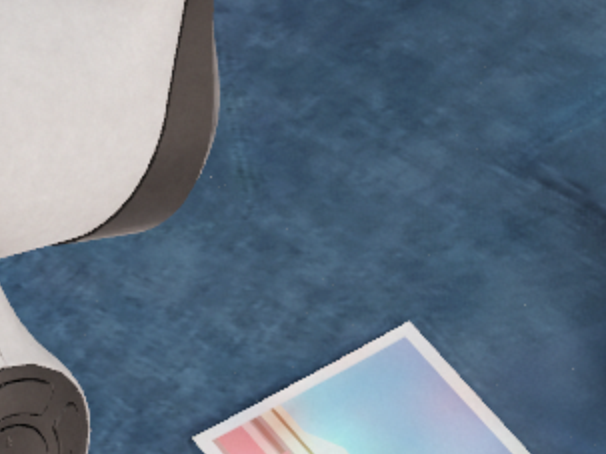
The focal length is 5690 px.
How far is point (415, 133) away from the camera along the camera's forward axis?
2031 mm

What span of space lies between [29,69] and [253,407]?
0.757 ft

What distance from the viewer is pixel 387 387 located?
195.3 centimetres

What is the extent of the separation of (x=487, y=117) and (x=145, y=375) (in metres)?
0.169

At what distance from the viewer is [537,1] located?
2073mm

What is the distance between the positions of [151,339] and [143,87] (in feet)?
0.680

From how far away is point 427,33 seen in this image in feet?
6.768

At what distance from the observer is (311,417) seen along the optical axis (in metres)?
1.944

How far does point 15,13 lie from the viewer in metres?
1.763

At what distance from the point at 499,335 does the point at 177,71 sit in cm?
23.0

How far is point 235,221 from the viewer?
2.004 meters

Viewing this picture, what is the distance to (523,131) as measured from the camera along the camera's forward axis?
6.664 feet

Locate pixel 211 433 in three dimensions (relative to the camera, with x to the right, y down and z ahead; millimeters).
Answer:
(-31, 70, 1939)

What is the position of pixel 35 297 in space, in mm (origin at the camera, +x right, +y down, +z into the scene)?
(-93, 24, 1981)

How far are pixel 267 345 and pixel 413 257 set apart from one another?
65 millimetres

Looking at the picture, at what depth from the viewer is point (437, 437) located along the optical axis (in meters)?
1.938

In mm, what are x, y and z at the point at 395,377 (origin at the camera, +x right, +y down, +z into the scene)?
(32, 52, 1955)
